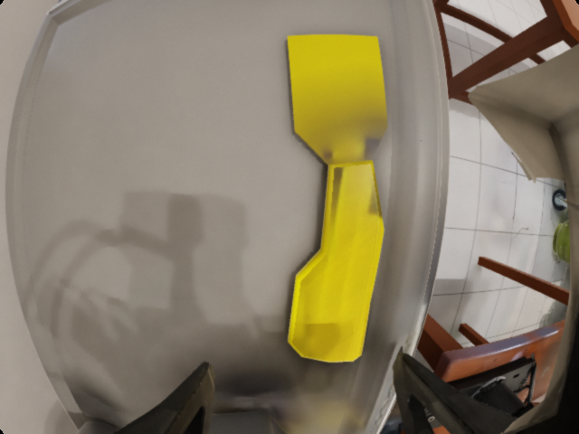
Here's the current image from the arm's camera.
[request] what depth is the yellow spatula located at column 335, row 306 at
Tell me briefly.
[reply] Close to 13.2 cm.
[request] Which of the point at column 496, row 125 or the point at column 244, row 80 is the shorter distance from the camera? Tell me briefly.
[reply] It looks like the point at column 496, row 125 is nearer.
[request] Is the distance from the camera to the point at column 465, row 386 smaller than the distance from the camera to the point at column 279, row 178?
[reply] No
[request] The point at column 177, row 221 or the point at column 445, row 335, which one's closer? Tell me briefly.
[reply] the point at column 177, row 221
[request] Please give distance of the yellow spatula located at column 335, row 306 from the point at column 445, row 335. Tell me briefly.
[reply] It comes to 30.2 cm.
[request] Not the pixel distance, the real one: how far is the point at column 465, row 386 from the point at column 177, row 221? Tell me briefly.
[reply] Straight line: 32.2 cm.
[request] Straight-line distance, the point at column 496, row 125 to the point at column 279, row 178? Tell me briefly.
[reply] Approximately 12.6 cm.
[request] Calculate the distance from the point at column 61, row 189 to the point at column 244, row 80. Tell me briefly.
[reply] About 16.7 cm apart.
